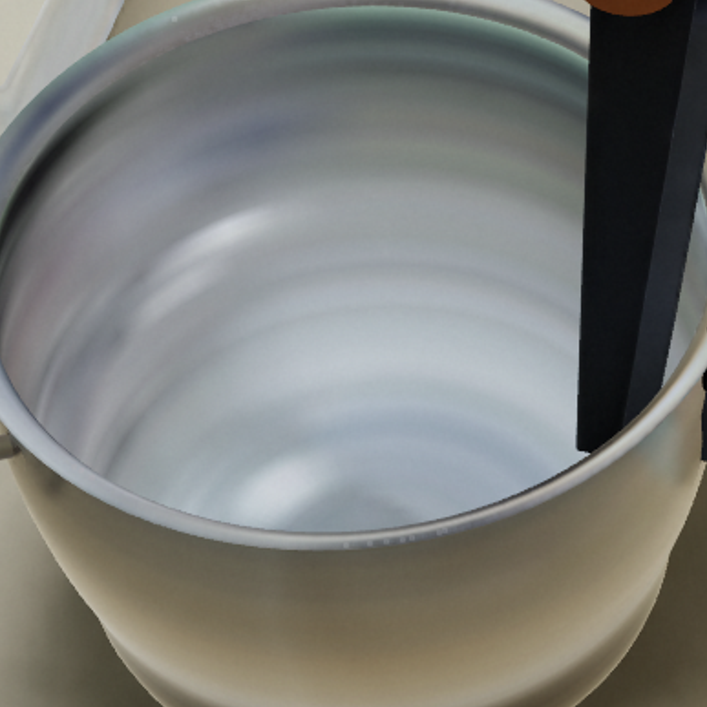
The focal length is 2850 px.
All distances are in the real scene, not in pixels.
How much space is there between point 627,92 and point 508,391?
9.9cm

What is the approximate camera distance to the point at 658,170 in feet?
0.868

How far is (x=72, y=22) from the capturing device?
0.427 m

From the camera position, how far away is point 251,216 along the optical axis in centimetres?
34.3

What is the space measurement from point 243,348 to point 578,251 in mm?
45

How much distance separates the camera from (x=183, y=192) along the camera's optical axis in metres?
0.336

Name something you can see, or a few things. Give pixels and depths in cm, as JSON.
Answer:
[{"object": "steel bowl", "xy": [382, 563], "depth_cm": 27.4}]

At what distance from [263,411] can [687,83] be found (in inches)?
4.37

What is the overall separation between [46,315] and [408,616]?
0.067m

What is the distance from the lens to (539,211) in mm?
338

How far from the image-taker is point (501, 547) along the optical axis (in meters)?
0.277

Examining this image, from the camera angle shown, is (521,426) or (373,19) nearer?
(373,19)

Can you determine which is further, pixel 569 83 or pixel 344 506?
pixel 344 506

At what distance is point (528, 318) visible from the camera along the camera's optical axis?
34.7 centimetres

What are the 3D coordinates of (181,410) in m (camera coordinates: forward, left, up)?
(0.350, 0.021, -0.007)

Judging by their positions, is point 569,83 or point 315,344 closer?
point 569,83

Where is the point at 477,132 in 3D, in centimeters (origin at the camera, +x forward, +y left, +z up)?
(33.5, -1.5, 2.6)

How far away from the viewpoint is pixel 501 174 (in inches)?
13.29
